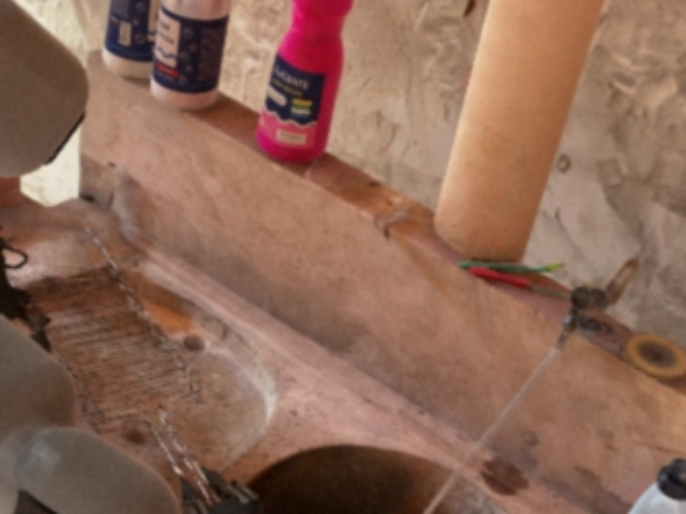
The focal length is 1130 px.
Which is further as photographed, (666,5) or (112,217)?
(112,217)

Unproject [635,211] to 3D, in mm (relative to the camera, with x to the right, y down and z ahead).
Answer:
(505, -78, 1936)

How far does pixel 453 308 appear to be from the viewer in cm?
157.1

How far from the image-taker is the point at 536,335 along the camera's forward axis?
4.929ft

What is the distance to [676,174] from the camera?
1.861 meters

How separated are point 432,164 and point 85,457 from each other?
135.0 centimetres

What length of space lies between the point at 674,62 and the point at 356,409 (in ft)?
2.466

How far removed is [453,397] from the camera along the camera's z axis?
163.6 cm

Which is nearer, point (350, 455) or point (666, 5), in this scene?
point (350, 455)

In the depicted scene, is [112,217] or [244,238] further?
[112,217]

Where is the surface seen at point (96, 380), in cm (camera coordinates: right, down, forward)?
(-36.4, 18.3, 166.5)

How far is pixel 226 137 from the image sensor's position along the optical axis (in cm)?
171.2

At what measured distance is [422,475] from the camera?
162.0cm

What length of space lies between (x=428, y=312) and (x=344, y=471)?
261 mm

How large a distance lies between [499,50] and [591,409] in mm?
489

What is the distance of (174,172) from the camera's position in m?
1.815

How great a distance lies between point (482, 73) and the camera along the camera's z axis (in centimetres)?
144.1
